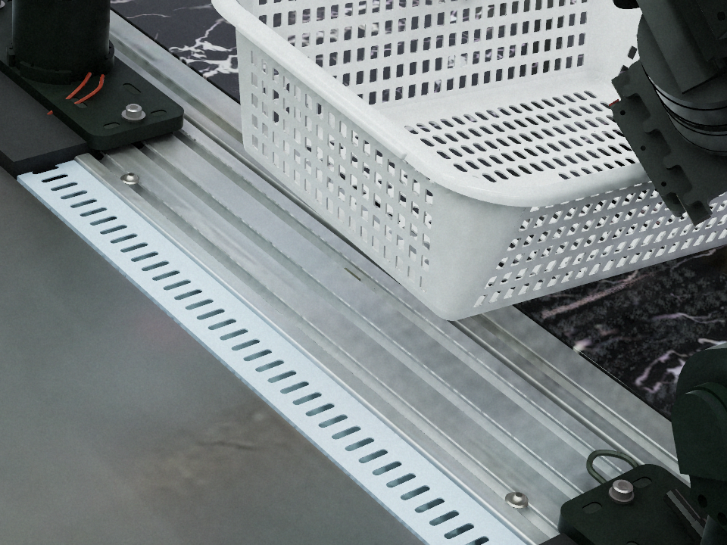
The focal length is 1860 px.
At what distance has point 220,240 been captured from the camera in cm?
109.3

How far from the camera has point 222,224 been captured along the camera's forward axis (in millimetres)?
1107

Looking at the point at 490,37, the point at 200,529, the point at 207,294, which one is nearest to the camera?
the point at 200,529

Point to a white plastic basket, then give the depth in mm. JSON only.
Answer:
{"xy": [466, 235], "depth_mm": 910}

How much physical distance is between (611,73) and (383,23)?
19.2 cm

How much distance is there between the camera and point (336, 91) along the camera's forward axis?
36.92 inches

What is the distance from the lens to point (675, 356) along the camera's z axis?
104.1 cm

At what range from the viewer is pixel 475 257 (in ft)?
3.013

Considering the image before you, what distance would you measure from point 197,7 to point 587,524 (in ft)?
1.991

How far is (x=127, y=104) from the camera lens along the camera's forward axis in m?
1.187

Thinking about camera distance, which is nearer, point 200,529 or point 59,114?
point 200,529

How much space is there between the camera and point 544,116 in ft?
3.854

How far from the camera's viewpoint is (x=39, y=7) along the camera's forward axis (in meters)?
1.175

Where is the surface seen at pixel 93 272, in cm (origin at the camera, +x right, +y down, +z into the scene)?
(-15.3, 0.0, 105.3)

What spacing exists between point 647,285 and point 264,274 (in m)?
0.228

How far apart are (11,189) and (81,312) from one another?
0.135 metres

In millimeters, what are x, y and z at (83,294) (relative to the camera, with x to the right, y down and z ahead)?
(-155, 12, 1034)

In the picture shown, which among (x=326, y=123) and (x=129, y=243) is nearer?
(x=326, y=123)
